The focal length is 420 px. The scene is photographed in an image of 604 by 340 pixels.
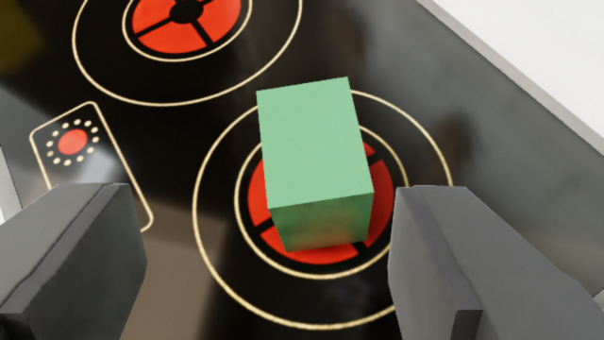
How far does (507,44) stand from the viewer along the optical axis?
175 millimetres

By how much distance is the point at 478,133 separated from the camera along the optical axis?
15.3cm

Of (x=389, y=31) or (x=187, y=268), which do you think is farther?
(x=389, y=31)

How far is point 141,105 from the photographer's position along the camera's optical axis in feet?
0.567

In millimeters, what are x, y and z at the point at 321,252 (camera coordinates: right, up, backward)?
(6, -27, -138)

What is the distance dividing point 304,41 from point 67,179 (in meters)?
0.110

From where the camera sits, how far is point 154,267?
0.461 ft

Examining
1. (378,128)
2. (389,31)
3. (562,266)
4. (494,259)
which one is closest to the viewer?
(494,259)

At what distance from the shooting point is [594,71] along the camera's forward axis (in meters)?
0.165

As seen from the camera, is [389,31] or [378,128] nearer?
[378,128]

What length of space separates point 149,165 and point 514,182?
0.131m

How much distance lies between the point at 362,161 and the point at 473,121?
6.9 centimetres

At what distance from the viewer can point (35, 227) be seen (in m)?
0.063

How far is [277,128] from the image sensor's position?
11.5 cm

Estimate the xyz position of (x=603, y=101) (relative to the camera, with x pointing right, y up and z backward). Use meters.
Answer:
(0.113, 0.026, -0.159)

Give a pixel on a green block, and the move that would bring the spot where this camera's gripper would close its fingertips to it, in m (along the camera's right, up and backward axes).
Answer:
(321, 192), offset (0.012, 0.006, -0.020)

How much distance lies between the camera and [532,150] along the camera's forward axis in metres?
0.148

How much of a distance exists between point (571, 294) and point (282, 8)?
6.74 inches
